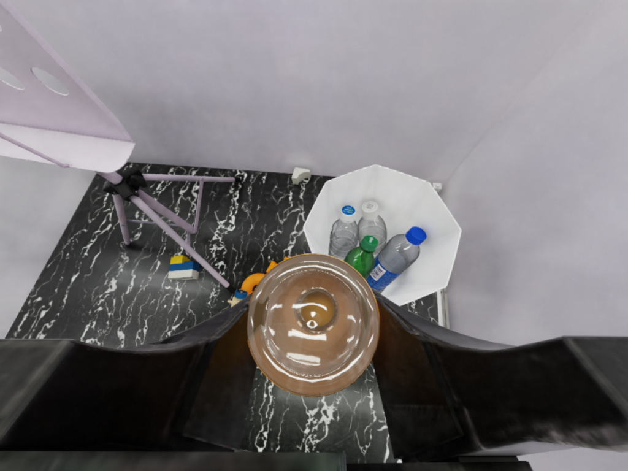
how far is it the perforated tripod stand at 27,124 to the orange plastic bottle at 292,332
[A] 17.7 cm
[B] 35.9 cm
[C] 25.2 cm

[B]

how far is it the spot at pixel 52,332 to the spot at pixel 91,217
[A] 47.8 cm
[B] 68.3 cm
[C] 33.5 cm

[C]

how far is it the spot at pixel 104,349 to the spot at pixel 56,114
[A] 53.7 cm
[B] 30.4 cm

[B]

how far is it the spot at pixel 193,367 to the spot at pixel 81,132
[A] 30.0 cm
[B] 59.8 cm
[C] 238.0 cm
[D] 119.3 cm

[A]

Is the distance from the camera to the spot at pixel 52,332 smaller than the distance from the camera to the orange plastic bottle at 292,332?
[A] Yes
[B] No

[B]

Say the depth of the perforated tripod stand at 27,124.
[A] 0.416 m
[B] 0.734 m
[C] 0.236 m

[C]

